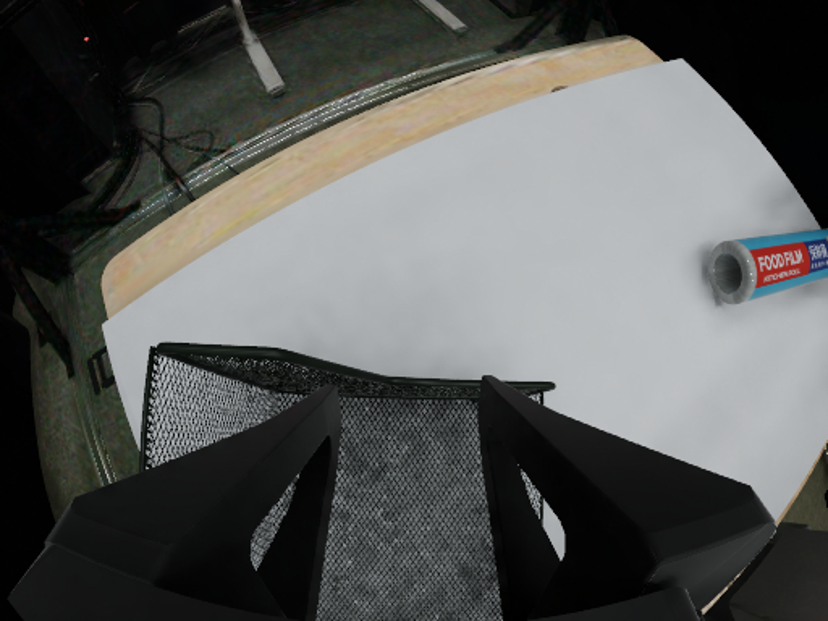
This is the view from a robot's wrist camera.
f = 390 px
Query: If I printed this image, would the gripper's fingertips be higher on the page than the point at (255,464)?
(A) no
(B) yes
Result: (B) yes
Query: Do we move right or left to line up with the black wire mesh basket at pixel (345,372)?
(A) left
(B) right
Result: (A) left
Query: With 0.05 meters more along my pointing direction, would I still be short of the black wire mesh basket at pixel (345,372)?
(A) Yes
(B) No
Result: (B) No
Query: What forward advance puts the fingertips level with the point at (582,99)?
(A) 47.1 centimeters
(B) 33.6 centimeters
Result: (B) 33.6 centimeters
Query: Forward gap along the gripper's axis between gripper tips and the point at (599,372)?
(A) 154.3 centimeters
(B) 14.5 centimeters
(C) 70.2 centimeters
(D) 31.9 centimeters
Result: (B) 14.5 centimeters
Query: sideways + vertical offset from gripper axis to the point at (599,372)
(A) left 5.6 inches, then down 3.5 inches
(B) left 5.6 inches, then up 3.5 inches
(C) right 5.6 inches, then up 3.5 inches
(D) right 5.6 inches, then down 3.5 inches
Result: (D) right 5.6 inches, then down 3.5 inches
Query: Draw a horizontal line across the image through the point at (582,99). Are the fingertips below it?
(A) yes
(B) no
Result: (A) yes
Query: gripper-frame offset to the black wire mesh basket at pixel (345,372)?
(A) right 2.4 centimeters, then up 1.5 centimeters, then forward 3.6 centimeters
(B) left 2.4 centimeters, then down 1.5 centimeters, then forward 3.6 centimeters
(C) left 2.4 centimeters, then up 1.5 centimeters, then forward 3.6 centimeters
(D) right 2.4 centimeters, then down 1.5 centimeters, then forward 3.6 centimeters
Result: (B) left 2.4 centimeters, then down 1.5 centimeters, then forward 3.6 centimeters
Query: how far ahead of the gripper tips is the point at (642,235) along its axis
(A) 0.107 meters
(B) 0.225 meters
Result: (B) 0.225 meters
